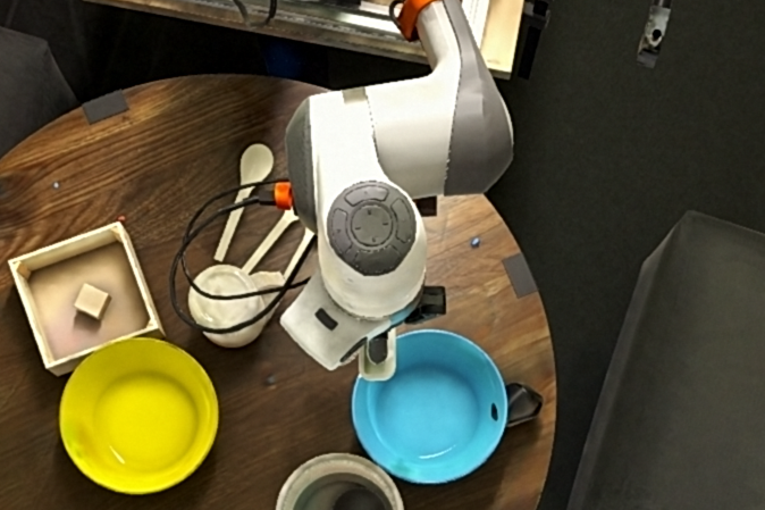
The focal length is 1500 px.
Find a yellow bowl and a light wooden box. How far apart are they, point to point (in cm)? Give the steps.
Yellow bowl: pixel (162, 424), depth ≈ 173.1 cm
Light wooden box: pixel (57, 278), depth ≈ 174.5 cm
Offset across the image ≈ 21.1 cm
Depth offset = 174.5 − 173.1 = 1.4 cm
Straight-line distance = √(offset across the image² + depth offset²) = √(21.1² + 1.4²) = 21.1 cm
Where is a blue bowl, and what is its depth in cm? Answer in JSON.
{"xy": [430, 433], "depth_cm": 174.7}
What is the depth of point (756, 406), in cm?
244.8
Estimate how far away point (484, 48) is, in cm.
207.7
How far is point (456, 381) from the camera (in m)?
1.76
